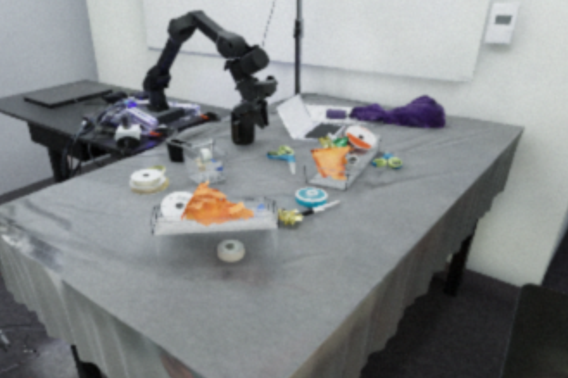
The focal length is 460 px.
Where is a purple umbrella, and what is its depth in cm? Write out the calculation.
Pixel: (420, 116)
Edges: (326, 111), (444, 111)
Apparent span = 444 - 326 = 118 px
Real span ≈ 40.8 cm
Depth = focal length * real span / apparent span = 460 * 40.8 / 118 = 159.1 cm
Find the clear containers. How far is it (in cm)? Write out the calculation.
Pixel: (170, 225)
Edges: (152, 229), (279, 222)
Apparent span = sqrt((279 - 152)^2 + (229 - 222)^2) = 127 px
Real span ≈ 25.0 cm
Depth = focal length * real span / apparent span = 460 * 25.0 / 127 = 90.6 cm
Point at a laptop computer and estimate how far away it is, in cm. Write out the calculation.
Pixel: (78, 90)
Edges: (33, 103), (103, 88)
Apparent span = sqrt((103 - 33)^2 + (103 - 88)^2) = 72 px
Real span ≈ 34.2 cm
Depth = focal length * real span / apparent span = 460 * 34.2 / 72 = 218.5 cm
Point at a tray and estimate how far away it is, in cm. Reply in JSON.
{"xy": [351, 175], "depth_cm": 120.0}
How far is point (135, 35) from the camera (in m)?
2.820
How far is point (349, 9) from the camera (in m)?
1.858
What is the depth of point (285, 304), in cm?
81.5
